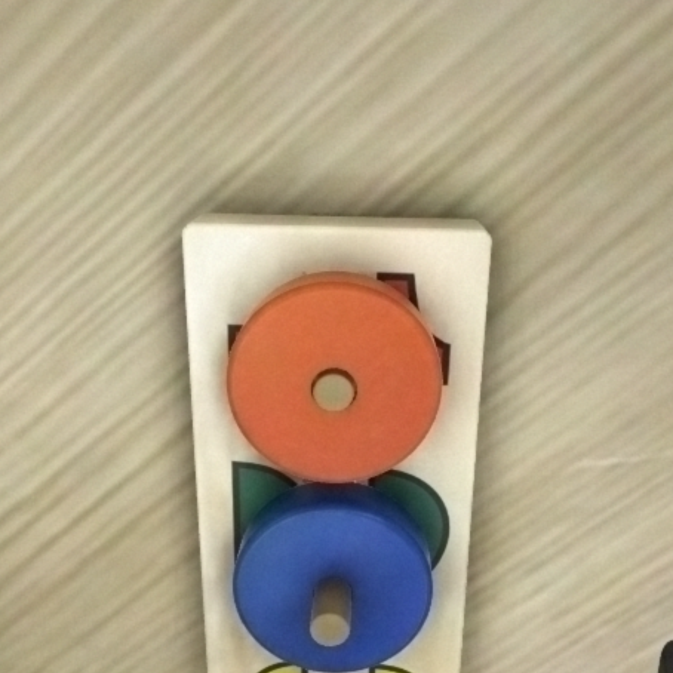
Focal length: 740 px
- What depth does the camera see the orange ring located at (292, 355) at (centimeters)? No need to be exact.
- ~12 centimeters
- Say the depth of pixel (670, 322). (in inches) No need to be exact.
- ~6 inches
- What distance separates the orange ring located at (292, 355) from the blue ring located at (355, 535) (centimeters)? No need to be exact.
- ~4 centimeters
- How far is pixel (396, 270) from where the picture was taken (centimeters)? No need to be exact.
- ~13 centimeters
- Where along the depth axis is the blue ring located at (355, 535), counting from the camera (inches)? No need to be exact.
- ~5 inches
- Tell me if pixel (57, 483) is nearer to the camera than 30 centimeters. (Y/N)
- Y
